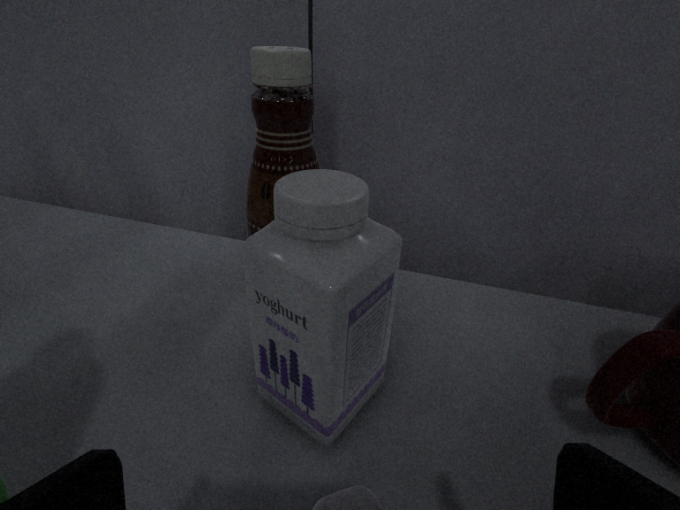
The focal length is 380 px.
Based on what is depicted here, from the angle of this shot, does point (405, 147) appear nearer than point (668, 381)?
No

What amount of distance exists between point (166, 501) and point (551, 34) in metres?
0.314

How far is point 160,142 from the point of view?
0.338m

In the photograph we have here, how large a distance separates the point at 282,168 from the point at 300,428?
0.146m

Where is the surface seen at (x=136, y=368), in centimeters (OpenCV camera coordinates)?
(-12.0, 6.7, 22.7)

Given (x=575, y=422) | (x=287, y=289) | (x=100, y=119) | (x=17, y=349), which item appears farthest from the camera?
(x=100, y=119)

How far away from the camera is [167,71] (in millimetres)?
305

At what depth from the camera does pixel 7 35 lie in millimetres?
334

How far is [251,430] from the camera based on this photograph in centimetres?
19.6

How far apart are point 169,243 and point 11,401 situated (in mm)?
171

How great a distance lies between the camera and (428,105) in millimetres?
264

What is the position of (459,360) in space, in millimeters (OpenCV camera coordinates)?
(75, 67, 241)

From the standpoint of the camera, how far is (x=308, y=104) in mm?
222

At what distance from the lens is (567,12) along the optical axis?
8.57 inches

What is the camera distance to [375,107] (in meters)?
0.275

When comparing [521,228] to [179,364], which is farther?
[521,228]

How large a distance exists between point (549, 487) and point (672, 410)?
0.220 feet
